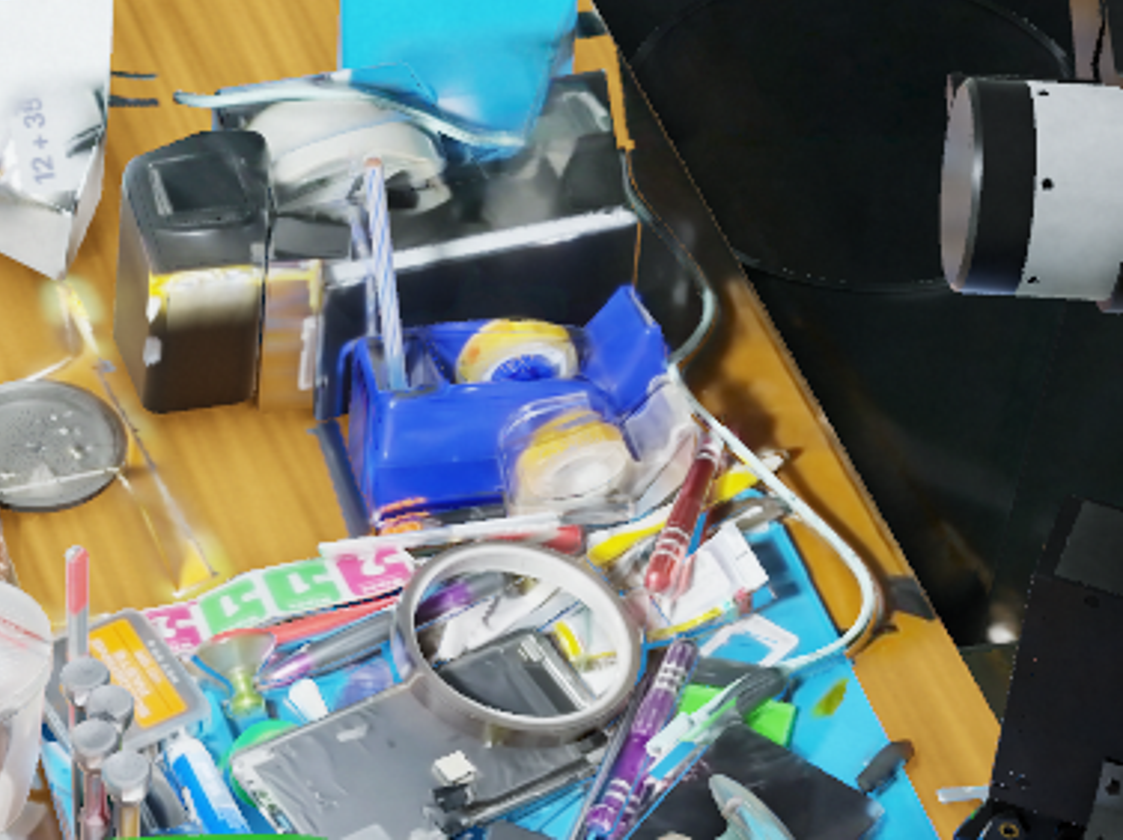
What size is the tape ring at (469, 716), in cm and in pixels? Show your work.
Physical size ~ 9.0 cm
Edge pixels: (393, 614), (636, 674)
Apparent size = sqrt((636 - 393)**2 + (674 - 614)**2) = 250 px
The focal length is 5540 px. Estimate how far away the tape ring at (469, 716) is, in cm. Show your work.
Depth = focal length * physical size / apparent size = 5540 * 9.0 / 250 = 199.4 cm
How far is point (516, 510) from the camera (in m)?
2.061
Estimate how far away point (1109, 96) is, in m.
1.529
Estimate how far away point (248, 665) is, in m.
1.988
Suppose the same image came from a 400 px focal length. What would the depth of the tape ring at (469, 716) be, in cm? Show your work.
Depth = focal length * physical size / apparent size = 400 * 9.0 / 250 = 14.4 cm
